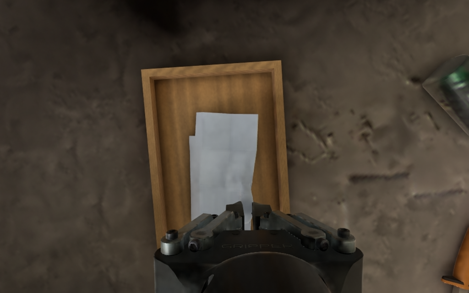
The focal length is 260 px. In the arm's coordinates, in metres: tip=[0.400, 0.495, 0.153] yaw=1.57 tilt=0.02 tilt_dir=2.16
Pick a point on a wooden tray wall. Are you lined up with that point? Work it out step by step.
Wooden tray wall: pixel (266, 67)
Where the gripper would land: (241, 187)
Error right in the picture ~ 0.026 m
Error up in the picture ~ 0.132 m
Picture right, in the arm's axes = (cos(yaw), sin(yaw)) = (cos(1.57), sin(1.57)) = (0.001, 1.000)
Picture up, in the arm's axes = (-sin(yaw), cos(yaw)) = (-1.000, 0.001)
Move = error right * picture right + error up * picture up = 0.026 * (0.001, 1.000) + 0.132 * (-1.000, 0.001) = (-0.132, 0.026) m
New position = tip + move = (0.400, 0.495) + (-0.132, 0.026) = (0.268, 0.521) m
Distance to move = sqrt((-0.132)**2 + 0.026**2) = 0.135 m
Lined up (within 0.02 m)? 0.135 >= 0.02, so no
